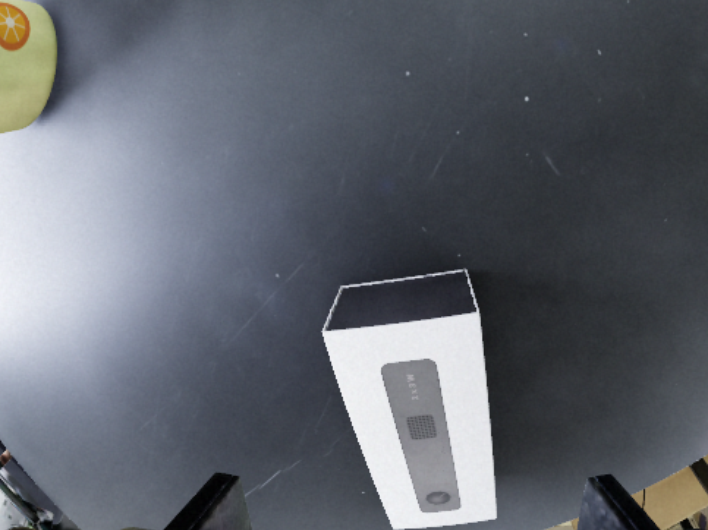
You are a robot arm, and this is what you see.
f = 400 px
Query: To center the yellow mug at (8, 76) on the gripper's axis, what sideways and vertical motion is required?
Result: 219 millimeters to the left, then 152 millimeters up
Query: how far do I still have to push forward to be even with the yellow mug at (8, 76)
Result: 27 millimeters
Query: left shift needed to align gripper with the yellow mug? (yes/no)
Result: yes
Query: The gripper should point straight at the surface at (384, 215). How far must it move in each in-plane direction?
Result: 14 millimeters to the left, then 82 millimeters up
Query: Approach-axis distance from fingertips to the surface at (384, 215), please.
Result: 95 millimeters
